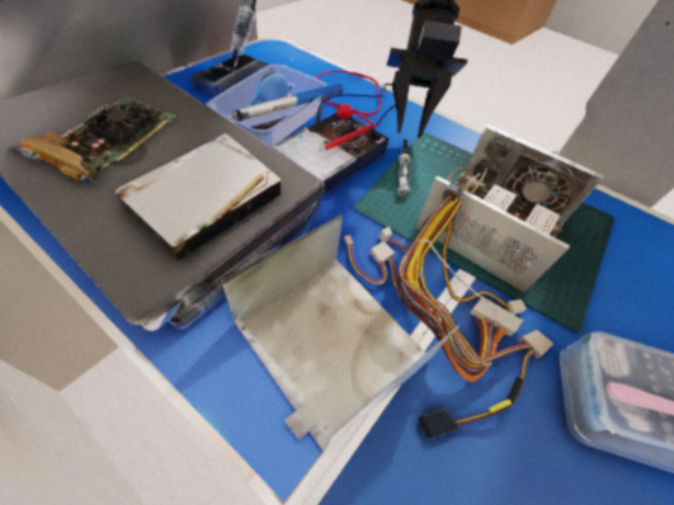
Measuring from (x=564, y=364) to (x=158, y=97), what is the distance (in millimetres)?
587

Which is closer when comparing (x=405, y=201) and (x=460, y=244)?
(x=460, y=244)

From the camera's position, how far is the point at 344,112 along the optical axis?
1.761 feet

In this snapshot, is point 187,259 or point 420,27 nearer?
point 187,259

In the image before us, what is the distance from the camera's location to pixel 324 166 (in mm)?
470

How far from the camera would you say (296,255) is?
350 mm

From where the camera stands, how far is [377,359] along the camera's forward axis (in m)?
0.348

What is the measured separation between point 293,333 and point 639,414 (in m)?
0.296

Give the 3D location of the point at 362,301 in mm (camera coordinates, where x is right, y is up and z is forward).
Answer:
(27, -53, 386)

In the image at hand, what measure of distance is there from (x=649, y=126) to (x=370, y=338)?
52.7 centimetres

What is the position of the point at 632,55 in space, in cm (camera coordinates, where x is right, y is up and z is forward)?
(40.0, 26.7, 50.0)

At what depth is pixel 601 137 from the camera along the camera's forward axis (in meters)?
0.579

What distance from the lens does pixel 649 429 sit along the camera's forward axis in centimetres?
28.7

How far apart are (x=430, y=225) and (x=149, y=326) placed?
292 millimetres

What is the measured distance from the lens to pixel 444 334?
331 millimetres

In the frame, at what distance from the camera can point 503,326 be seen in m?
0.375

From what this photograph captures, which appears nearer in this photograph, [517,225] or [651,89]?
[517,225]
